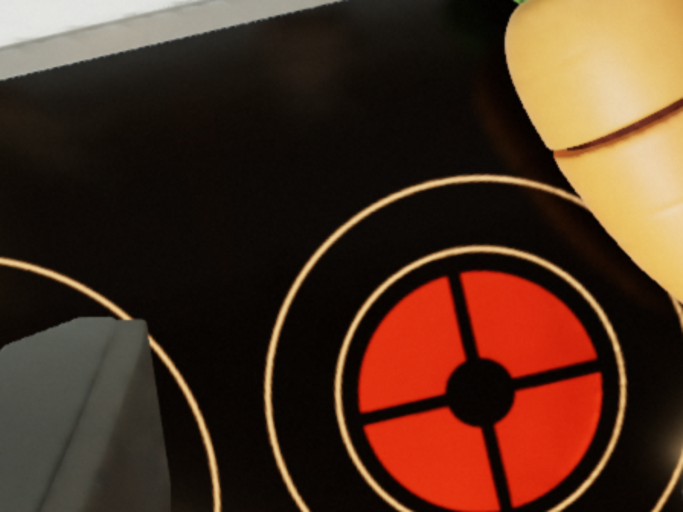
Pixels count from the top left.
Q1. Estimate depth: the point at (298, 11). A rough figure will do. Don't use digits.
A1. seven inches

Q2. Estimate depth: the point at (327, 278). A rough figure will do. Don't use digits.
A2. seven inches

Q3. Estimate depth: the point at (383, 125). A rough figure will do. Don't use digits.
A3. seven inches

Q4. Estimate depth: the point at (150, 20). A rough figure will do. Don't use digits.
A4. seven inches

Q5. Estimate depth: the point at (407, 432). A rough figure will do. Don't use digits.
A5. seven inches

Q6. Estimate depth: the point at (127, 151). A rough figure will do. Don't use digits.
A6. seven inches

